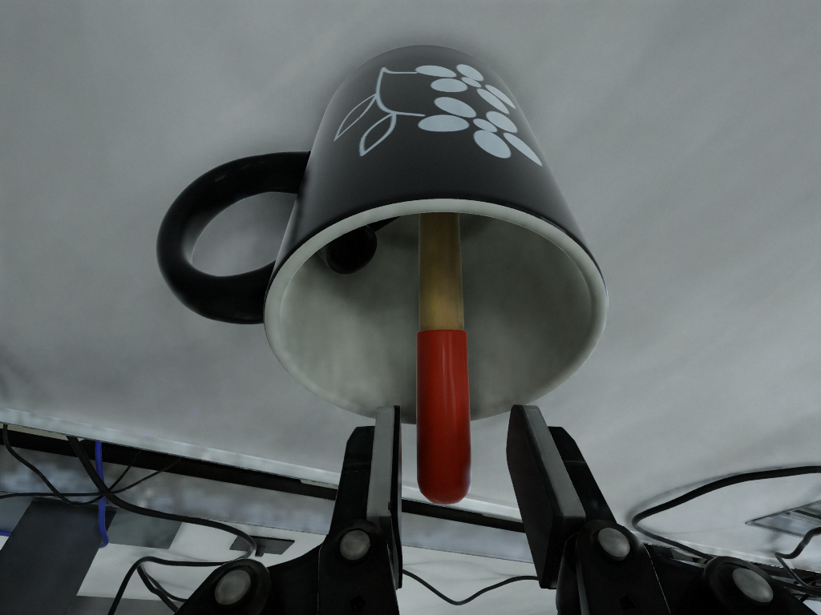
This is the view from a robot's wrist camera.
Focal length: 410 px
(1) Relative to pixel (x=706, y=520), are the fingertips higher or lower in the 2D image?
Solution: Higher.
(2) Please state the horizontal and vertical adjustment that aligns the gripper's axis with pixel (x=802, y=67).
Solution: 12.9 centimetres to the right, 10.1 centimetres up.
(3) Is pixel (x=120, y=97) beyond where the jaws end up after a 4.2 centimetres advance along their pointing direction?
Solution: Yes.
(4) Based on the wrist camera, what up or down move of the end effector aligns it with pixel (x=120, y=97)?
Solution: 9.1 centimetres up.
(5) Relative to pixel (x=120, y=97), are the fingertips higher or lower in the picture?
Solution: Lower.
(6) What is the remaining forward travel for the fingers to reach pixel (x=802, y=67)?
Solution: 7.6 centimetres.
